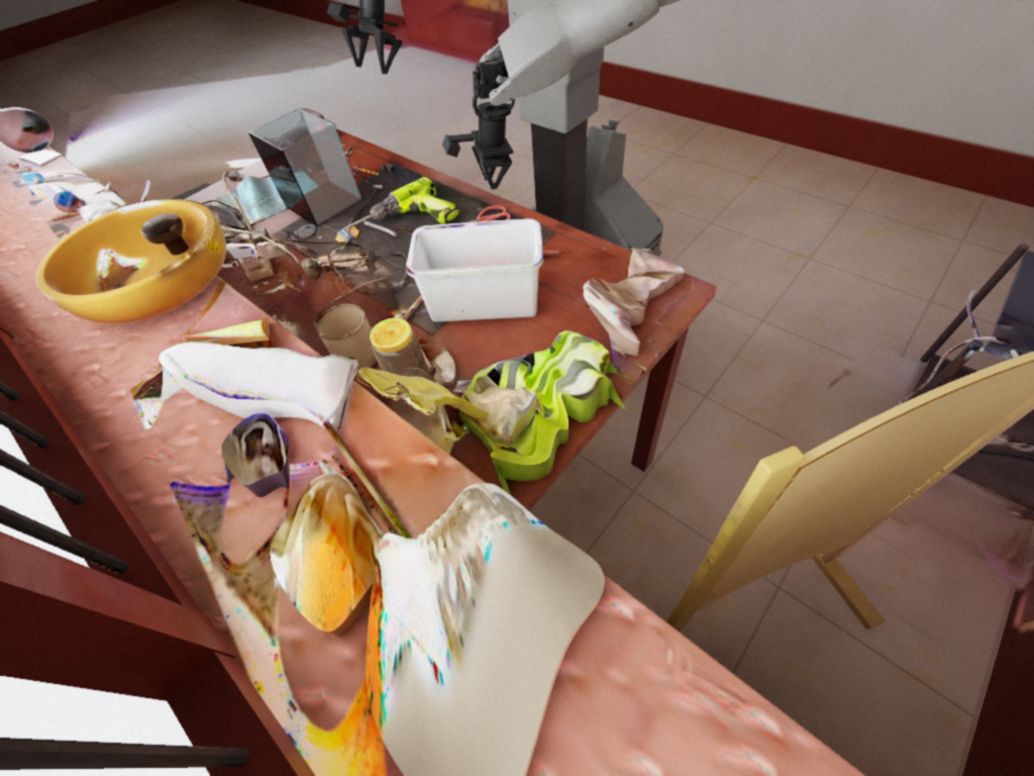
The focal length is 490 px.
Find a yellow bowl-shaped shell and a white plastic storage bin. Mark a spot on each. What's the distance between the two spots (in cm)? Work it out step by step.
Yellow bowl-shaped shell: at (123, 269), depth: about 84.2 cm
White plastic storage bin: at (466, 271), depth: about 88.7 cm
Gap in the image plane: about 57.8 cm
Depth gap = 88.7 - 84.2 = 4.5 cm
Distance = sqrt(gap in the image plane^2 + depth gap^2) = sqrt(57.8^2 + 4.5^2) = 58.0 cm
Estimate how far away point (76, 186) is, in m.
1.060
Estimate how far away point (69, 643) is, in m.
0.324
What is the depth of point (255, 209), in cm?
133.2
